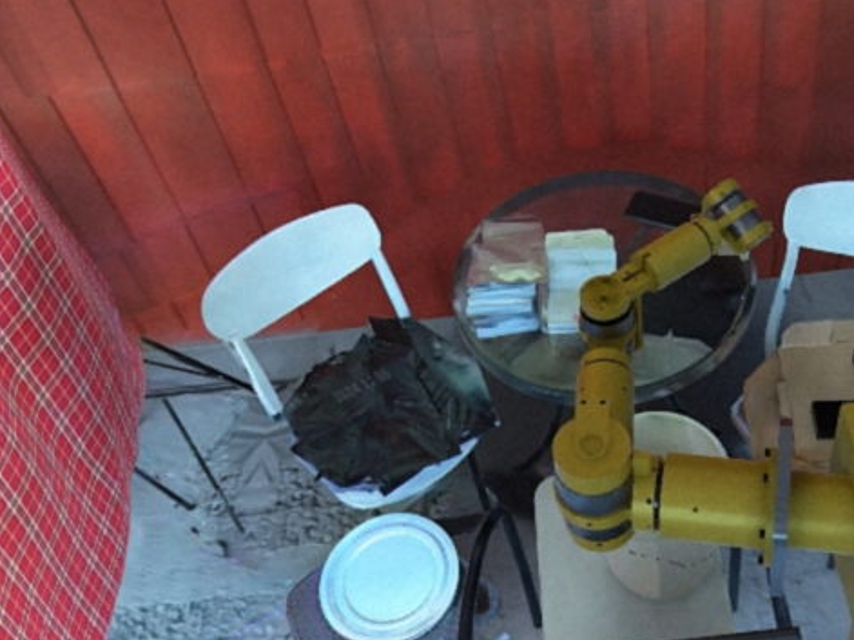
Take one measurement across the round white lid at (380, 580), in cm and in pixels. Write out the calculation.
Real size: about 25.1 cm
Endpoints: (321, 580), (458, 580)
Size in pixels = 458 - 321 = 137 px
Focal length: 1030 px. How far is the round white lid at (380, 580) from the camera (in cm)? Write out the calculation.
Depth = focal length * real size / size in pixels = 1030 * 25.1 / 137 = 188.7 cm
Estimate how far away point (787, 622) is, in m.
1.572
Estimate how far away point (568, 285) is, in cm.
192.5
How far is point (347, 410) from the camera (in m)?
2.136
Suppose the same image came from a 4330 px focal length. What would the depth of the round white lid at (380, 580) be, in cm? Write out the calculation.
Depth = focal length * real size / size in pixels = 4330 * 25.1 / 137 = 793.3 cm
